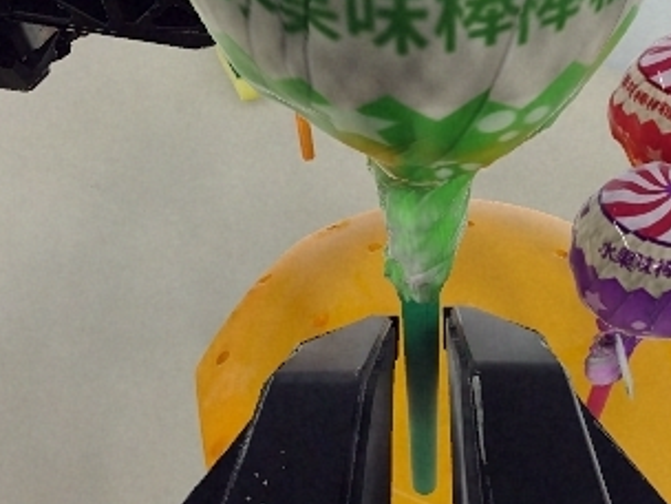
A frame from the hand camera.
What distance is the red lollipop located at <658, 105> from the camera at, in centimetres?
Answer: Estimated at 10.0 centimetres.
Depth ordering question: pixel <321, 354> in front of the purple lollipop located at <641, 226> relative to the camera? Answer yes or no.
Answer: yes
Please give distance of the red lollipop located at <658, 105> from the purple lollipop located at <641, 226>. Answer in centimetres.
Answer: Just about 3.0 centimetres.
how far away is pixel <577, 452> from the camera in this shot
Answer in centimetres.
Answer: Its depth is about 3.6 centimetres.
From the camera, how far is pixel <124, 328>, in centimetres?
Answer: Roughly 46.1 centimetres from the viewpoint.
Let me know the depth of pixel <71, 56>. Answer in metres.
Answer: 0.733 metres or so.
